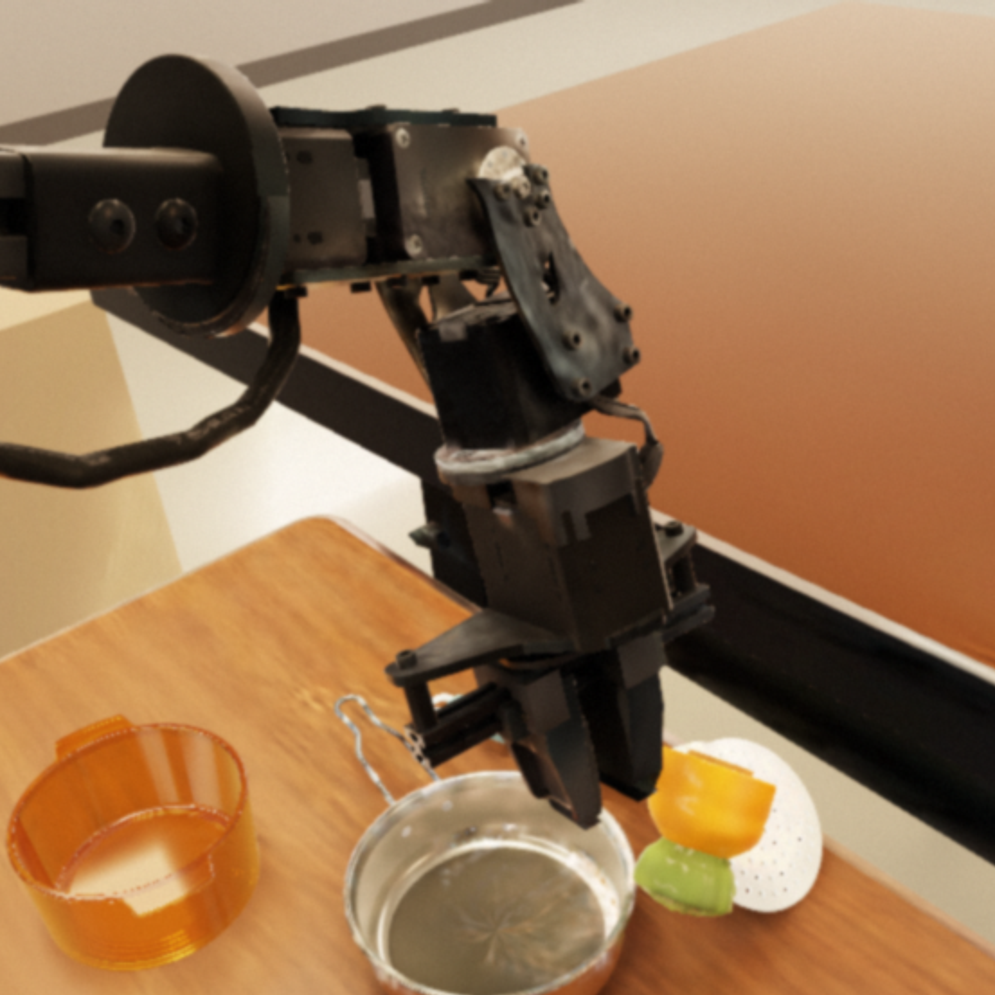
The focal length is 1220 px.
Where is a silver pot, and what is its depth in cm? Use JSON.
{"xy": [439, 878], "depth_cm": 43.7}
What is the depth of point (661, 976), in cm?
39.7
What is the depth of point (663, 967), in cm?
39.9
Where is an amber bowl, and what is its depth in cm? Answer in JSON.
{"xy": [157, 805], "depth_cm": 48.0}
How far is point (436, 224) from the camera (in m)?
0.27
